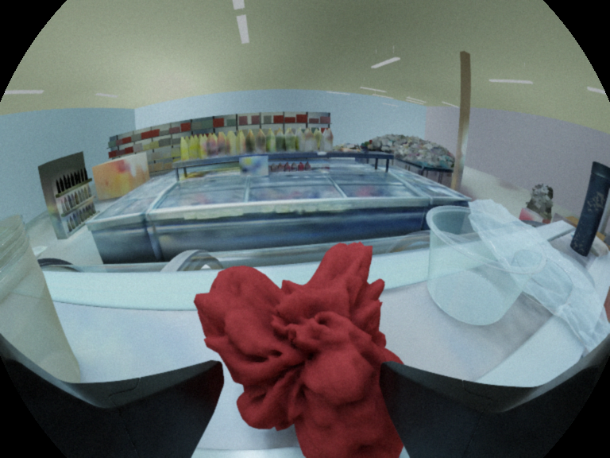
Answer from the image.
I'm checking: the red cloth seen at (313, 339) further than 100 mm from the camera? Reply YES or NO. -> NO.
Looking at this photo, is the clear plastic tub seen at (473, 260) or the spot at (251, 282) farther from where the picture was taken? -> clear plastic tub seen at (473, 260)
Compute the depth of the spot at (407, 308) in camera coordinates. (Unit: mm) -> 200
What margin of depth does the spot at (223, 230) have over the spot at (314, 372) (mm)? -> 1634
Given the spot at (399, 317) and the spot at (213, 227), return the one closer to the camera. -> spot at (399, 317)
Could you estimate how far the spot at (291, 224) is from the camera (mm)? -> 1794
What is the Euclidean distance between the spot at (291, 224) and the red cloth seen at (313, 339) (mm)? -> 1715
